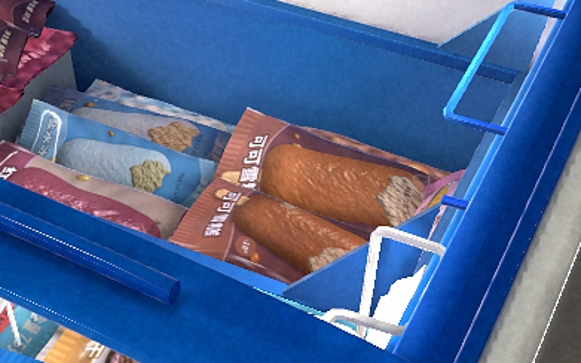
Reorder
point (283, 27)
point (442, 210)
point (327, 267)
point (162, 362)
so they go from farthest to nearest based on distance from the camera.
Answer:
point (283, 27) → point (442, 210) → point (327, 267) → point (162, 362)

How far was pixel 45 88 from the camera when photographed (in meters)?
1.01

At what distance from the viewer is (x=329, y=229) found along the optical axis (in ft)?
2.70

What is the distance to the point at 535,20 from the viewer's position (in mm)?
795

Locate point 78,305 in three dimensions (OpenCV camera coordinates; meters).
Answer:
(-0.089, 0.052, 0.487)

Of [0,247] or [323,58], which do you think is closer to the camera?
[0,247]

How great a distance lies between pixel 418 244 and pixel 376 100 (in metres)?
0.37

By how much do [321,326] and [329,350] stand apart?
0.040ft

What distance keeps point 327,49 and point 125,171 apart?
187 mm

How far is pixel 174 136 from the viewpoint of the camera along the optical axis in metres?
0.94

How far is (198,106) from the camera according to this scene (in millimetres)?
1029

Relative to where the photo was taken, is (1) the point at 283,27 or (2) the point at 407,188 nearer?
(2) the point at 407,188

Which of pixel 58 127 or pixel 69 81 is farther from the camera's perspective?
pixel 69 81

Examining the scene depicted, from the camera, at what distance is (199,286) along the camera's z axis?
50.0 cm

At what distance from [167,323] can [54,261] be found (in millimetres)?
59

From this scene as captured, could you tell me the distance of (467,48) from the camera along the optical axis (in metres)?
0.85

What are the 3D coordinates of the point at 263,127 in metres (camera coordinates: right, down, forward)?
(-0.021, -0.043, 0.916)

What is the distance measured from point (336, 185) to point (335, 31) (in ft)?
0.40

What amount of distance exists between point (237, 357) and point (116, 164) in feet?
1.48

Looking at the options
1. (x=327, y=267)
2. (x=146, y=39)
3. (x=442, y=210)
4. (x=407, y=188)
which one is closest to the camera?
(x=327, y=267)

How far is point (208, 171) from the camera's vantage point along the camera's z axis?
2.965ft

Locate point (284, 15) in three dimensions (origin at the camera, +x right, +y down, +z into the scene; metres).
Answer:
(-0.005, -0.131, 0.903)

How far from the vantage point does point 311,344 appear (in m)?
0.48
